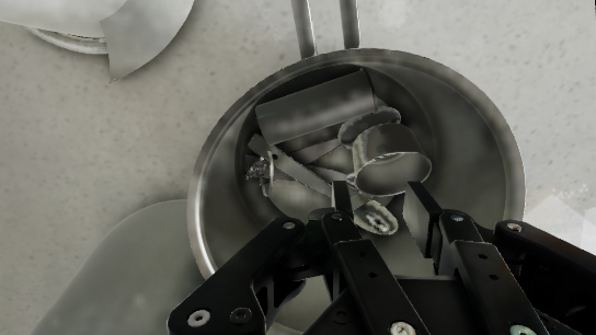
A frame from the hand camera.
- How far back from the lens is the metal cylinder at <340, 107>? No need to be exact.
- I'd say 0.21 m.
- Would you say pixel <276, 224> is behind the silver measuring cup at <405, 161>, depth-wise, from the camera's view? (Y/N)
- N.
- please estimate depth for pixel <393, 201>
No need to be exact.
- Approximately 0.27 m.
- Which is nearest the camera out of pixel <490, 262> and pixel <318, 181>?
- Pixel <490, 262> is closer.
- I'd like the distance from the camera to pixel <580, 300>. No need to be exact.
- Somewhere near 0.10 m.
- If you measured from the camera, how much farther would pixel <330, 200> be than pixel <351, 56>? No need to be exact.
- Around 0.14 m, I think.
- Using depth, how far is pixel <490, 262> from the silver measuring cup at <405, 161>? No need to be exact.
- About 0.16 m apart.
